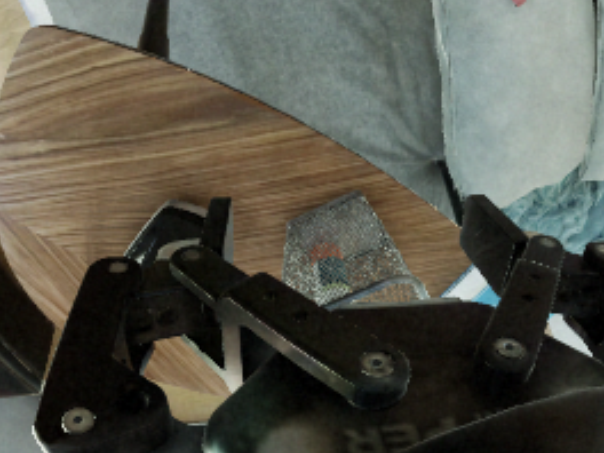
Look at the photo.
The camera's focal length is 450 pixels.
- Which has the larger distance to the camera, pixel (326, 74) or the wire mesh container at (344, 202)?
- Pixel (326, 74)
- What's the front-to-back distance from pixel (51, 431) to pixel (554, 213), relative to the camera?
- 0.947 m
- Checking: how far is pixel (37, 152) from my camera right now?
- 0.287 m
